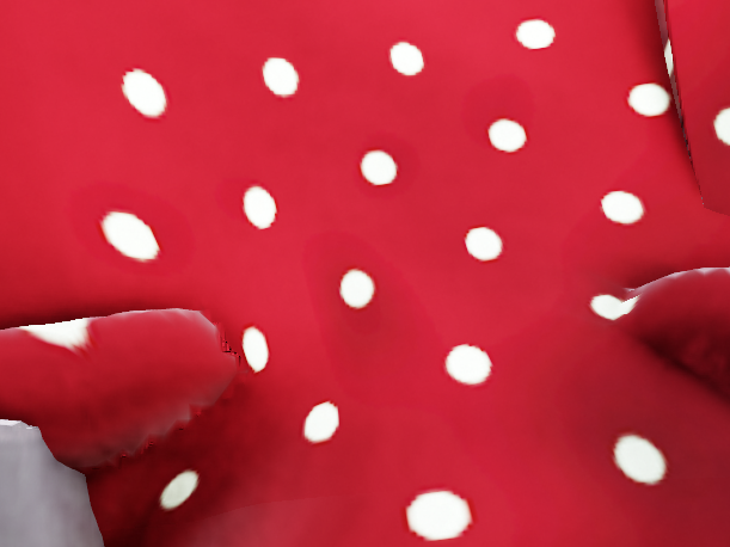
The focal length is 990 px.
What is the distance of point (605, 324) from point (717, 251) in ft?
0.059

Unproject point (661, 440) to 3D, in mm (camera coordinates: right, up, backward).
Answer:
(25, -14, -83)

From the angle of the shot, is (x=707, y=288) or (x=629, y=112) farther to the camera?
(x=629, y=112)

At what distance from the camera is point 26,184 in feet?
0.305

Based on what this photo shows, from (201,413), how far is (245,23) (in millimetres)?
41

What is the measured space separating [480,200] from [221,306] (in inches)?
1.14

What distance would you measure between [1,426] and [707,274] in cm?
6.1

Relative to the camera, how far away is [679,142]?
10.7 cm

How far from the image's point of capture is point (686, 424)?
0.280 ft

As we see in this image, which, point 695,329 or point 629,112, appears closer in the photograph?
point 695,329

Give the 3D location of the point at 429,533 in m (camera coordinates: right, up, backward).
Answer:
(0.005, -0.019, -0.074)

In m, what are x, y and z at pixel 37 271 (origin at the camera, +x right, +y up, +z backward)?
(-0.031, 0.000, -0.093)

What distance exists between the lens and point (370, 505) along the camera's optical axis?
0.260ft

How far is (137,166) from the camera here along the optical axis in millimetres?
98

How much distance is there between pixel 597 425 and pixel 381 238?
0.098 ft

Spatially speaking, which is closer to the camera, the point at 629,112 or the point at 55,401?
the point at 55,401

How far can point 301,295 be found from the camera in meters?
0.100

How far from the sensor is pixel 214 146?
0.333 feet

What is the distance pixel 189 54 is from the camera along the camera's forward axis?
0.332 ft

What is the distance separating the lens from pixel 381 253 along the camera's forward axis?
0.100 m

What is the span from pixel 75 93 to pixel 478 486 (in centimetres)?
5.3
